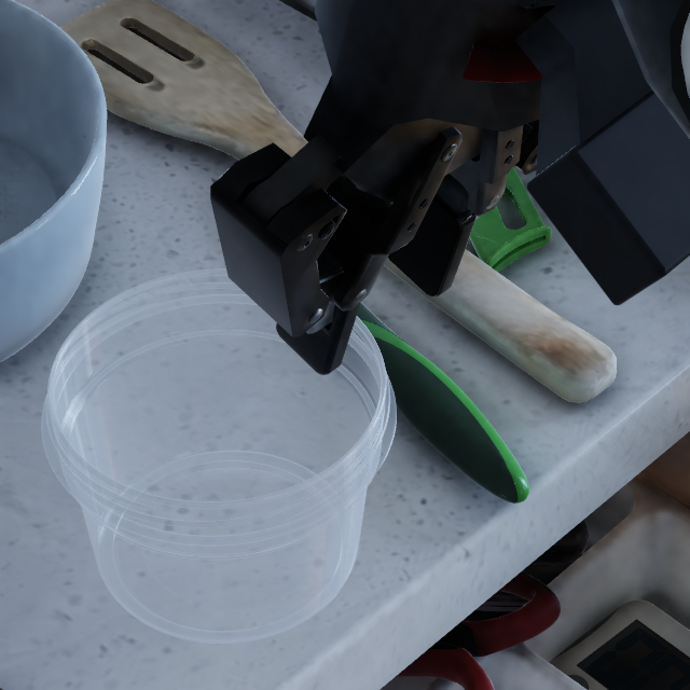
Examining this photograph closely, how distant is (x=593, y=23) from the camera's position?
1.891 feet

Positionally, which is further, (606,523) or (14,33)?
(606,523)

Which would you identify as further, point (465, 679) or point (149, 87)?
point (149, 87)

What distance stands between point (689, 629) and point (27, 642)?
12.25 inches

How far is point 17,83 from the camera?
0.957 meters

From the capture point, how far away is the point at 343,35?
61.9 cm

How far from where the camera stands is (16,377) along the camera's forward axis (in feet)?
2.941

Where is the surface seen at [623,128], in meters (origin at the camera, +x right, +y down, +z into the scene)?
(0.061, -0.047, 0.554)

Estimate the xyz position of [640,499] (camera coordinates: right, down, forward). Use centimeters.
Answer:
(11.6, 6.1, 99.7)

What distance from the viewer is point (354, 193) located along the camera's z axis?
2.222ft

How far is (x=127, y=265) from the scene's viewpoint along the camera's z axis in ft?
3.081

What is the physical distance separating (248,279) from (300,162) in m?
0.045

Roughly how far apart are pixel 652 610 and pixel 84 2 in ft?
1.125

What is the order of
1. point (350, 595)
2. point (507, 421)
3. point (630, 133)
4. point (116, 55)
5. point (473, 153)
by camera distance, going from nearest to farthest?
point (630, 133) → point (473, 153) → point (350, 595) → point (507, 421) → point (116, 55)

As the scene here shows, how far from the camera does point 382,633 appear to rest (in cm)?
82.1

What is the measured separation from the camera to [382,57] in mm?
612

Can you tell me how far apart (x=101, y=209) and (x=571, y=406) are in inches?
7.96

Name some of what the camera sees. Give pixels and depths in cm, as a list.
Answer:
- clear plastic container (212, 507): 74.6 cm
- green handled knife (410, 374): 87.1 cm
